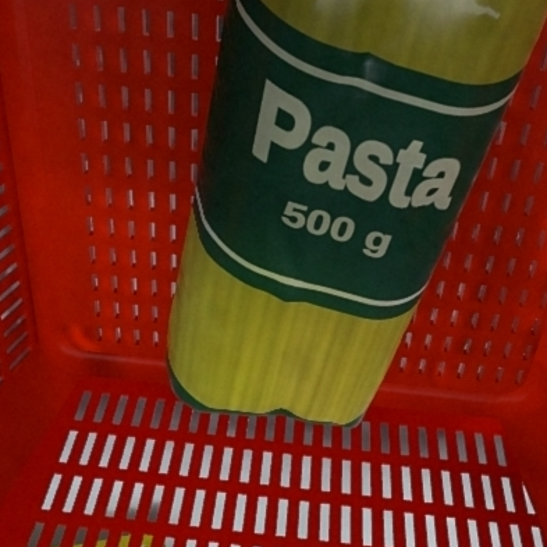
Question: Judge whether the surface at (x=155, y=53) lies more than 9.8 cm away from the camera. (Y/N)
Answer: Y

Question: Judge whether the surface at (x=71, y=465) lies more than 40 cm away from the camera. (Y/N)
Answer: N

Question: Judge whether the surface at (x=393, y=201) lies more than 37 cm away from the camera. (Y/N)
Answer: N

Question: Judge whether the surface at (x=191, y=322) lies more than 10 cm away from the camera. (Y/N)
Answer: Y

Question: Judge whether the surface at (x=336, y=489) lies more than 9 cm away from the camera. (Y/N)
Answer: Y

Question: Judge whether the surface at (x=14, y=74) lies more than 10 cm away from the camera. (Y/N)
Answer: Y

